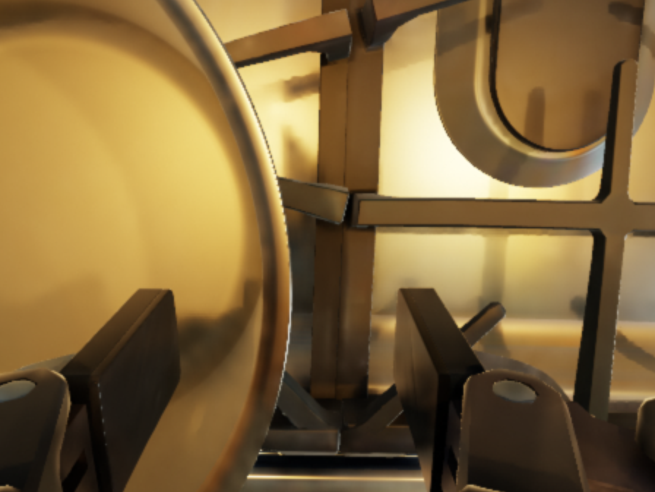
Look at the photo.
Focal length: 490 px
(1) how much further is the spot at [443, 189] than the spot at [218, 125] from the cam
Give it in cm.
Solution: The spot at [443, 189] sits 8.8 cm further back.
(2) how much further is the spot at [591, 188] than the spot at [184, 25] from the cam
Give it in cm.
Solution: The spot at [591, 188] sits 19.0 cm further back.
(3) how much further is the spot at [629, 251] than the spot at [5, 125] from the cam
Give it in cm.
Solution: The spot at [629, 251] sits 9.7 cm further back.
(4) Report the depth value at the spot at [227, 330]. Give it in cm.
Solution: It's 19.1 cm away.
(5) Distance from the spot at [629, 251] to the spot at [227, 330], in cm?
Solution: Best guess: 22.9 cm.
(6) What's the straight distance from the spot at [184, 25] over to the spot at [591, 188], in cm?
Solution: approx 25.6 cm
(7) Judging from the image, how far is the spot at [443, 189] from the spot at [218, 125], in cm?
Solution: About 13.8 cm, straight-line.
